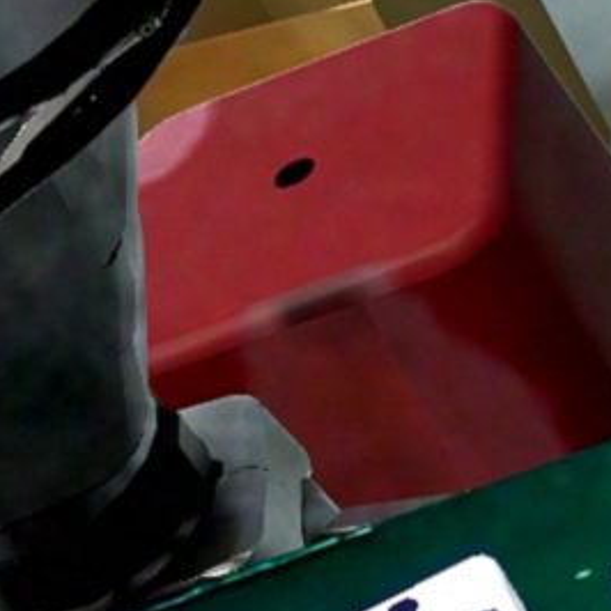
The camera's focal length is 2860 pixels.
How far from the camera would you say point (453, 474) is?
1.62 metres
Find the depth of point (104, 302).
0.83 metres
What's the camera's distance to point (200, 288)?
1.63 metres
How far off is point (534, 421) from point (453, 474)?
0.06 metres
Based on this photo, what's the distance between point (104, 302) and point (8, 138)?
0.07 metres
In this photo, does point (495, 299) lie less than 2.9 metres from the point the shot was taken from? Write 1 for yes and 0 for no.
1
Next: point (219, 320) or point (8, 138), which is closer to the camera?
point (8, 138)
